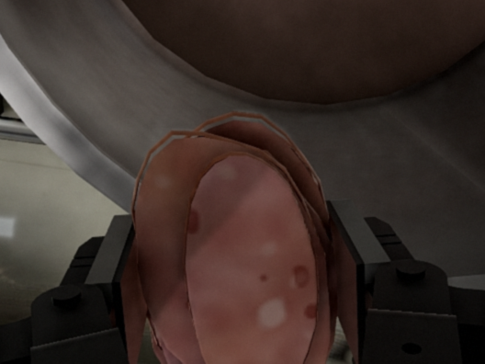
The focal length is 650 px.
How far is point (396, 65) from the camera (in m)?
0.446
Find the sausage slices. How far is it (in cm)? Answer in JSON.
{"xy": [225, 290], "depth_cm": 13.3}
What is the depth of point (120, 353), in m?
0.086
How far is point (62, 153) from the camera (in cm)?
21.1
